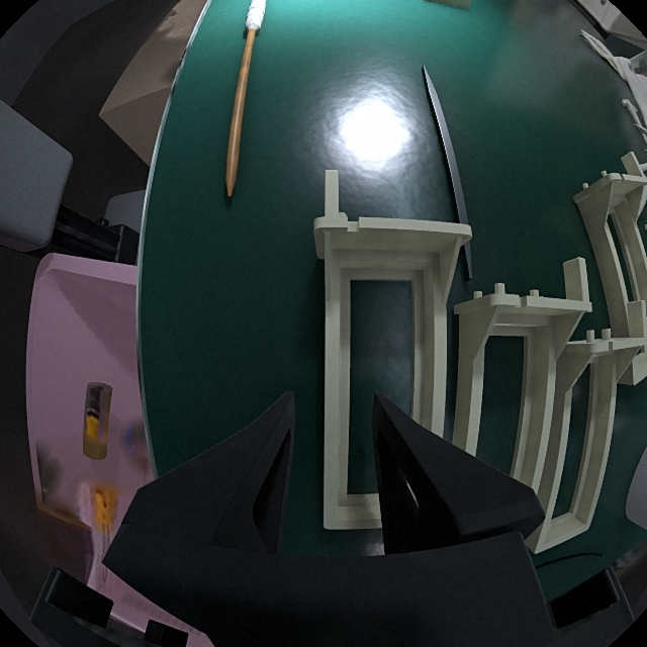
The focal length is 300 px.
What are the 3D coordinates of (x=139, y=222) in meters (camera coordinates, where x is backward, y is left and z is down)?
(-0.700, 0.526, -0.287)

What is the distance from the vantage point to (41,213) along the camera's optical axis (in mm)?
272

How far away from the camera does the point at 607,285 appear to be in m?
0.13

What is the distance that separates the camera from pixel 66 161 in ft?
0.96

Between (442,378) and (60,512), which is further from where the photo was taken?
(60,512)

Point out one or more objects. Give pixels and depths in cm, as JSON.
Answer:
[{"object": "white-tipped wooden stick", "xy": [258, 17], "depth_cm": 14.4}, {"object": "thin metal tweezers", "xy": [433, 95], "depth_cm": 13.8}]

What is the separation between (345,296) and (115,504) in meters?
0.75

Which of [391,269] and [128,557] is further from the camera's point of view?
[391,269]

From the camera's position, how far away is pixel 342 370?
0.432 ft

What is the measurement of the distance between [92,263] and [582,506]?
593 millimetres

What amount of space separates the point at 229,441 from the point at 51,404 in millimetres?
563

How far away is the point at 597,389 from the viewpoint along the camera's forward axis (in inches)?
4.97

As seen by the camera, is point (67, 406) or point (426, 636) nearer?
point (426, 636)

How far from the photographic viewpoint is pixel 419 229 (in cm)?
9.7

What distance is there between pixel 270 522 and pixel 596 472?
7.68 inches

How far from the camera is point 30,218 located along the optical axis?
0.827 feet

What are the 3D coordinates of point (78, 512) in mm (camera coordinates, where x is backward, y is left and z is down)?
(-372, 503, 387)

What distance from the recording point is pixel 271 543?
7.5 centimetres
